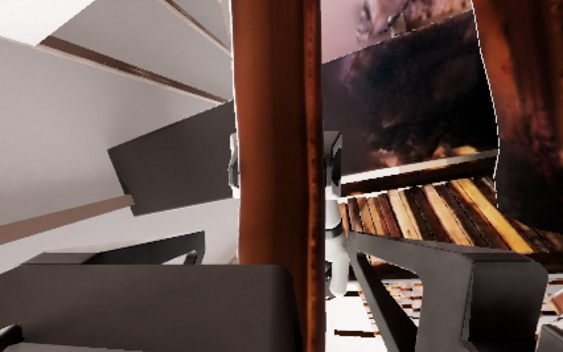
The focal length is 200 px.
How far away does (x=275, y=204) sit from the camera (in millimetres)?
130

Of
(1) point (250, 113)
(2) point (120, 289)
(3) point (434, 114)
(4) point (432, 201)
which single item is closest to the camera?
(2) point (120, 289)

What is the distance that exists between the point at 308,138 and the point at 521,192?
256 mm

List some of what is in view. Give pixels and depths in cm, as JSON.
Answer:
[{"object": "wooden slab", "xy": [524, 19], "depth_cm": 17.7}, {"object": "board", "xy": [357, 217], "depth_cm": 94.2}]

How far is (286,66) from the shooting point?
0.13 meters

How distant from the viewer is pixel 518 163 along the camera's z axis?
22.2 cm

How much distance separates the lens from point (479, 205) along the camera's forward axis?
80.5 cm

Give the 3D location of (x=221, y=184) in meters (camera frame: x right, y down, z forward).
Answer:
(-0.527, 0.065, 1.716)

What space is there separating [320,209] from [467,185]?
1037 millimetres

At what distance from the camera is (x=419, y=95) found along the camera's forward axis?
1197 mm

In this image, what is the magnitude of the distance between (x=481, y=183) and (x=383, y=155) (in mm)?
530

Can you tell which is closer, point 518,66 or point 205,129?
point 518,66

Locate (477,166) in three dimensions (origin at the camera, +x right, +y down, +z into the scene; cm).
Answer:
(78.8, -4.5, 85.4)

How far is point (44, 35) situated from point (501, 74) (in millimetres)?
862

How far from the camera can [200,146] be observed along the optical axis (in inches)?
65.82

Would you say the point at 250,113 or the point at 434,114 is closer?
the point at 250,113

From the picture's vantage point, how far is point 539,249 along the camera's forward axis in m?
0.65

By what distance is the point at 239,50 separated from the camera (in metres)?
0.14
